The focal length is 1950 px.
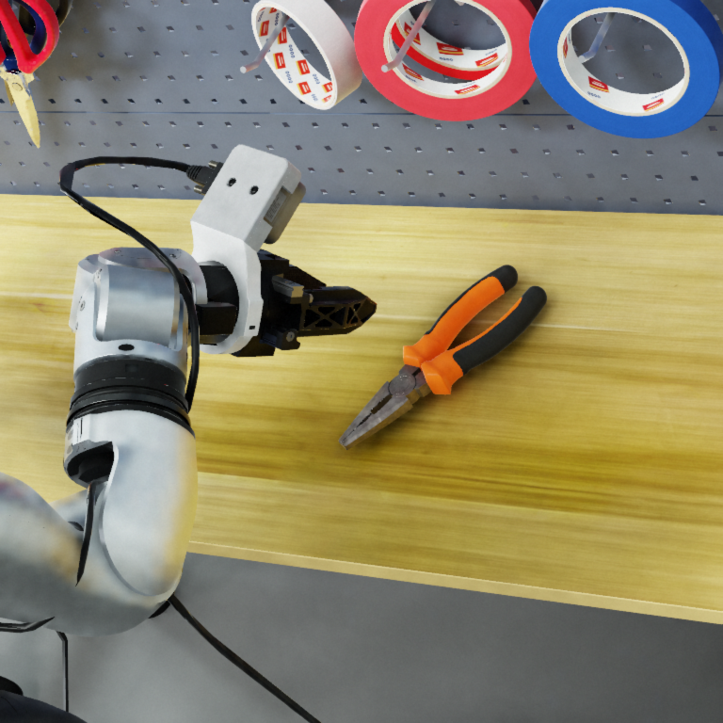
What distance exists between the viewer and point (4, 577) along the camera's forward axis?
89.5 cm

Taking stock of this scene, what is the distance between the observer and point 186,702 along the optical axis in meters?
2.028

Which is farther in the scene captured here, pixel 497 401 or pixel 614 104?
pixel 497 401

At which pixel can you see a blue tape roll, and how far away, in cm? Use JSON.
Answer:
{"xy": [560, 59], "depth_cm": 113.2}

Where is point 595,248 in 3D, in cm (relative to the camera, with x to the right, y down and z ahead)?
(15.7, -7.6, 130.9)

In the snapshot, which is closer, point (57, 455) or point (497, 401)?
point (497, 401)

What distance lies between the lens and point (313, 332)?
1179 mm

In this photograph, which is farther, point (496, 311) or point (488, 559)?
point (496, 311)

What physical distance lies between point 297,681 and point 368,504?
777mm

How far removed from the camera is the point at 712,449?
3.873ft

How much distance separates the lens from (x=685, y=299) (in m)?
1.255

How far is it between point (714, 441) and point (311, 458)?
27.1 cm

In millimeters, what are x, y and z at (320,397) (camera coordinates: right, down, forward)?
(-28, 25, 1323)

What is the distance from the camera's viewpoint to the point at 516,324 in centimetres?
127.5

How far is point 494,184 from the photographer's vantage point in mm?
1347

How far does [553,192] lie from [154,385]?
0.417 metres

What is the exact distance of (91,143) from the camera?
1.479m

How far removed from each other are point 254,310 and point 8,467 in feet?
1.107
